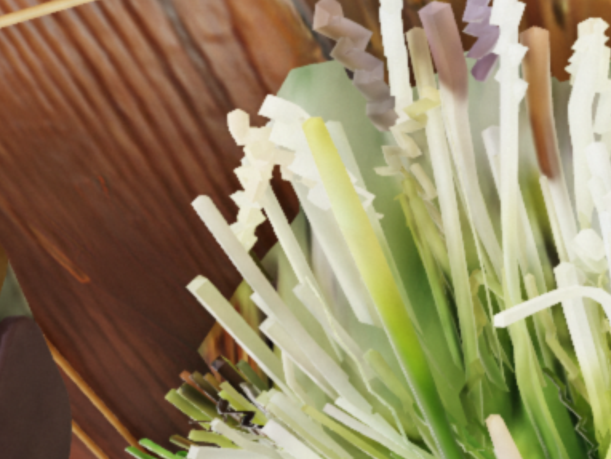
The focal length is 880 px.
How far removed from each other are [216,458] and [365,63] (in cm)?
8.8

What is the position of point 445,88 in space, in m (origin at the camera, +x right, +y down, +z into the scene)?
(0.027, -0.028, 0.172)

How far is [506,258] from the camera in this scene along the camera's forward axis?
0.192 meters

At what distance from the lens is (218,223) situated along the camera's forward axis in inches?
6.61

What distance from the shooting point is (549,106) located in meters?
0.174

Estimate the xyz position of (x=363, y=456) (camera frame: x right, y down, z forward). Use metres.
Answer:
(0.014, 0.053, 0.204)

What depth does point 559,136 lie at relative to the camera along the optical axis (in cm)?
18.7

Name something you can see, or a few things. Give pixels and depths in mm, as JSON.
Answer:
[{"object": "green onion", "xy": [339, 199], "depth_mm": 134}]

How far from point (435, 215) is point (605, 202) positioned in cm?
3.7

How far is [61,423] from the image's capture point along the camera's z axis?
133 millimetres

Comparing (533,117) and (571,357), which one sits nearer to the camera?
(533,117)

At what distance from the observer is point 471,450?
0.677ft

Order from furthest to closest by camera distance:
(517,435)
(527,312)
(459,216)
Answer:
1. (517,435)
2. (459,216)
3. (527,312)

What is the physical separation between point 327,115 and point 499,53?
38 mm

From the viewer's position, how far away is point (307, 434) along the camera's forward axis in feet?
0.628

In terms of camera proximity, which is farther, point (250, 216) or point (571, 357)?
point (571, 357)

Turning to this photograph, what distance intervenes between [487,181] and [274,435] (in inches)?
2.79

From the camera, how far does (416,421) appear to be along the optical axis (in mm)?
200
